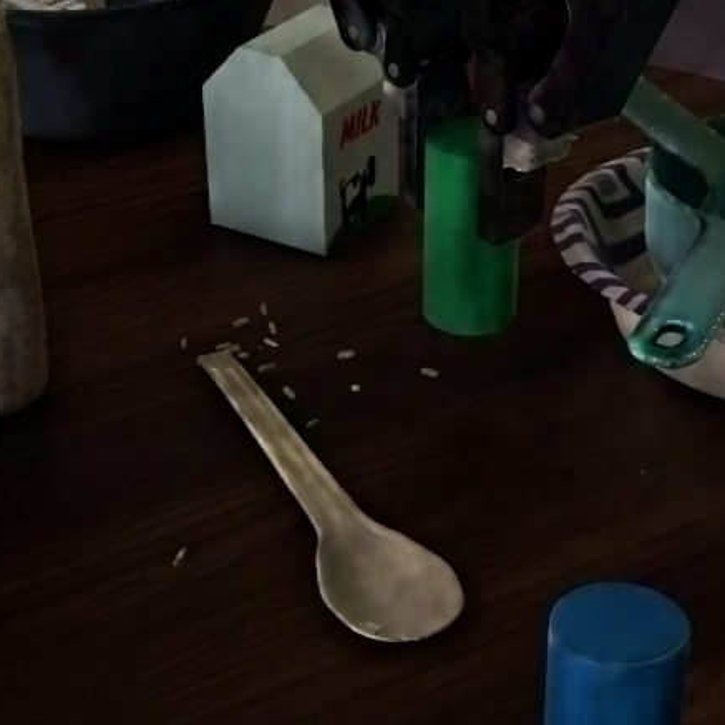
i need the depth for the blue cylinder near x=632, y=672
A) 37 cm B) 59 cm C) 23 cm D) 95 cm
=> A
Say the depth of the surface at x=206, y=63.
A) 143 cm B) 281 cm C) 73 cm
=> C
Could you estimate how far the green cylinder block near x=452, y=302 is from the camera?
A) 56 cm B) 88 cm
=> A
